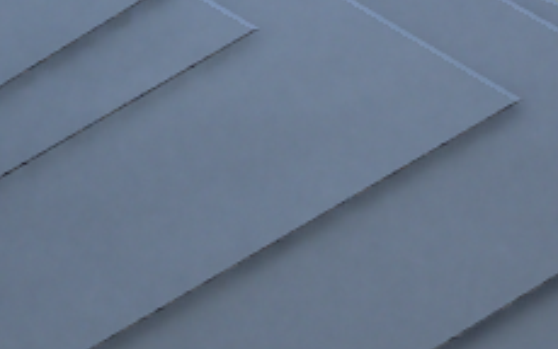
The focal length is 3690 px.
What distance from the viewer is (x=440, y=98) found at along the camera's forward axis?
1326 millimetres

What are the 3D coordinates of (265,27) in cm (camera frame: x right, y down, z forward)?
(-0.5, -5.6, 140.0)

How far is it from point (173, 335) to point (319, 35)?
18.0 centimetres

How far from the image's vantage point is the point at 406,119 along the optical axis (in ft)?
4.33

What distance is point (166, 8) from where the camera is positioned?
1428mm

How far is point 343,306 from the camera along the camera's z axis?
1.24 m

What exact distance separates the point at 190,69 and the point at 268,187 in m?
0.10

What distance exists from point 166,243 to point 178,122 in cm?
7.9

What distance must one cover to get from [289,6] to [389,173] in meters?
0.14

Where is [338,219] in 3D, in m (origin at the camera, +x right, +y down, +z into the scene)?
(0.021, 0.016, 1.283)

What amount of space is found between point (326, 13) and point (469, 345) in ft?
0.74

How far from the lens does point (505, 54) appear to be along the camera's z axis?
52.88 inches

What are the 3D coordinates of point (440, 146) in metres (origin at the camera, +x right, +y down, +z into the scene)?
(0.057, -0.010, 1.301)

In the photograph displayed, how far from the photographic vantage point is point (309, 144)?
1324 millimetres

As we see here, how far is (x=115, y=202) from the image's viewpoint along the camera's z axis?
4.348ft

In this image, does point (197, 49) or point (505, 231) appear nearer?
point (505, 231)

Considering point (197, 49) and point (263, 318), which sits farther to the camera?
point (197, 49)

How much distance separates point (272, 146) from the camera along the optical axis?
132.9 centimetres

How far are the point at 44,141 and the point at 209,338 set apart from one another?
6.16 inches

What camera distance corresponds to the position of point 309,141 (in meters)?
1.32
